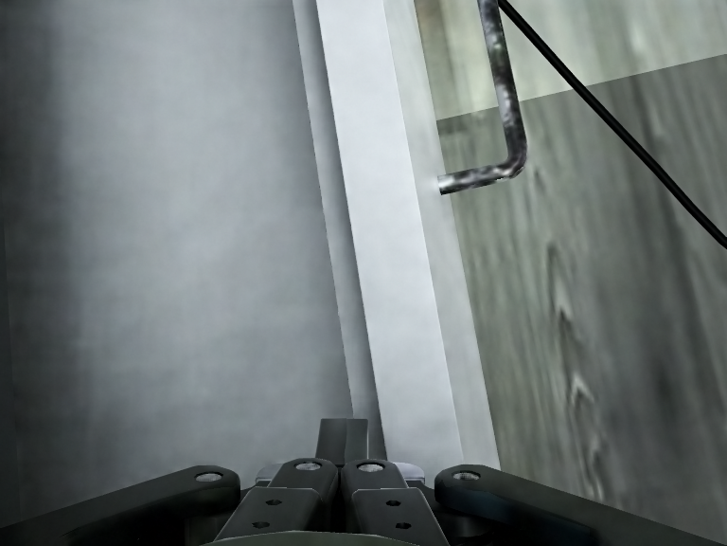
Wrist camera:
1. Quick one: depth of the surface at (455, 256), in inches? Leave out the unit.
12.5
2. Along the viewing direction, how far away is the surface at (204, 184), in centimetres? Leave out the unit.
35.8
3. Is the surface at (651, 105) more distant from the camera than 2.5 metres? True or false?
false
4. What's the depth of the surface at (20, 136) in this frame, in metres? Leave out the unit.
0.384
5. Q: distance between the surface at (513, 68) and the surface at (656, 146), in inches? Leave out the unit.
8.3
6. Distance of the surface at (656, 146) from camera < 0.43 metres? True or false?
false
